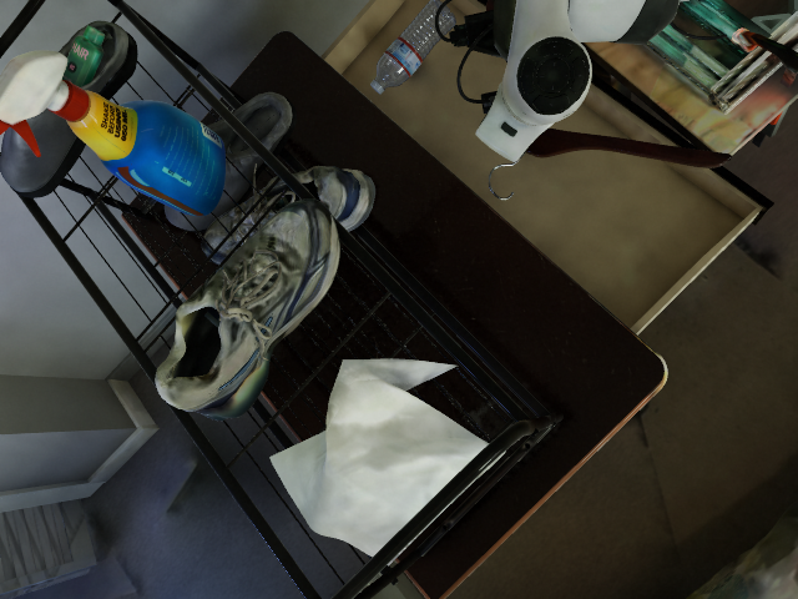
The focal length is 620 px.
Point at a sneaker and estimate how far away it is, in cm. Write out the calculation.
Position in the image: (230, 378)
Opposite edges: (181, 409), (318, 201)
Size in pixels = √((318 − 181)² + (409 − 201)²) = 249 px
Real size ≈ 25.9 cm
Distance = focal length × real size ÷ size in pixels = 620 × 25.9 ÷ 249 = 64.5 cm
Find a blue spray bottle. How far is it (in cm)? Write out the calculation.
Position in the image: (144, 129)
Opposite edges: (129, 186), (170, 104)
Size in pixels = √((170 − 129)² + (186 − 104)²) = 92 px
Real size ≈ 10.1 cm
Distance = focal length × real size ÷ size in pixels = 620 × 10.1 ÷ 92 = 68.1 cm
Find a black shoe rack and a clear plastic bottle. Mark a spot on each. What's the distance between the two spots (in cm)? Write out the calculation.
Black shoe rack: at (388, 577), depth ≈ 77.2 cm
Clear plastic bottle: at (409, 43), depth ≈ 113.1 cm
Offset across the image ≈ 81.7 cm
Depth offset = 113.1 − 77.2 = 35.9 cm
Total distance = √(offset across the image² + depth offset²) = √(81.7² + 35.9²) = 89.2 cm
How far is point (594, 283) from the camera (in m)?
1.021
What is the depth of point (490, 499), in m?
0.905
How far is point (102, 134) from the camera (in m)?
0.600
